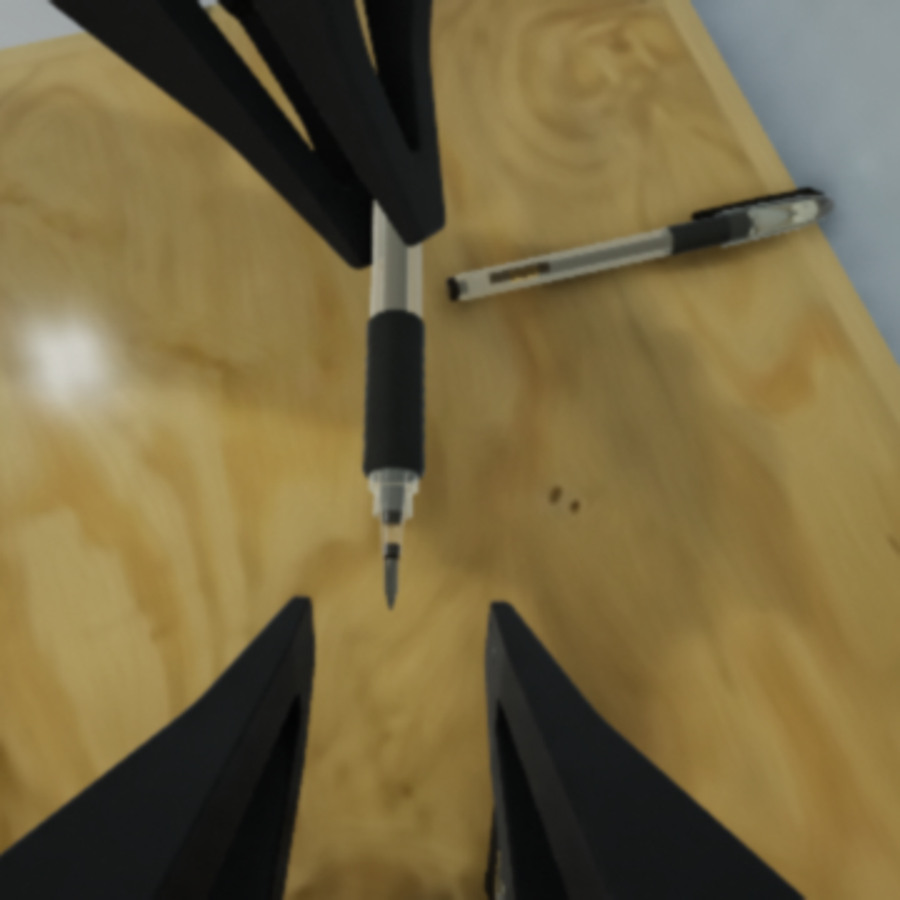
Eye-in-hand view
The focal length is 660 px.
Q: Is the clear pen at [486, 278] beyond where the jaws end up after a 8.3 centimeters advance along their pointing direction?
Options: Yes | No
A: Yes
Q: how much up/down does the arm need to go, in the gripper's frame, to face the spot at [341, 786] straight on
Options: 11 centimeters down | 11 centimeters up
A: 11 centimeters down
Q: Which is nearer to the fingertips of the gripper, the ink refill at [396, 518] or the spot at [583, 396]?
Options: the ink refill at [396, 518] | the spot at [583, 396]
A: the ink refill at [396, 518]
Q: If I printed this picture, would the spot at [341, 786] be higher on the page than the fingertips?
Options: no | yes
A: no
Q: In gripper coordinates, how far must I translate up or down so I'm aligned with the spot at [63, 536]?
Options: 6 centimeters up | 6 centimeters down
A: 6 centimeters down
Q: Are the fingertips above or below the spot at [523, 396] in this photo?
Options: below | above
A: below
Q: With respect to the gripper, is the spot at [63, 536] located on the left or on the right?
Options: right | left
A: left
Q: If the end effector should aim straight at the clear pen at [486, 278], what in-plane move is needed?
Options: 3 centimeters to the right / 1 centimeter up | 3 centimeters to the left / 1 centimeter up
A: 3 centimeters to the right / 1 centimeter up
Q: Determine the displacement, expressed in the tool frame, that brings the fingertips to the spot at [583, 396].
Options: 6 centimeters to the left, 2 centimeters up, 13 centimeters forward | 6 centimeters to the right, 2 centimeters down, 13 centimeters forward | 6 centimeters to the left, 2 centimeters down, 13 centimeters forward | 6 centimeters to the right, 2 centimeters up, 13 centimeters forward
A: 6 centimeters to the right, 2 centimeters down, 13 centimeters forward
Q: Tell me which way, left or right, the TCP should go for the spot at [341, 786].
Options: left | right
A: left
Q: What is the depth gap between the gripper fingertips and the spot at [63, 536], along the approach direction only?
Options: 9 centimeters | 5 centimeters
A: 9 centimeters
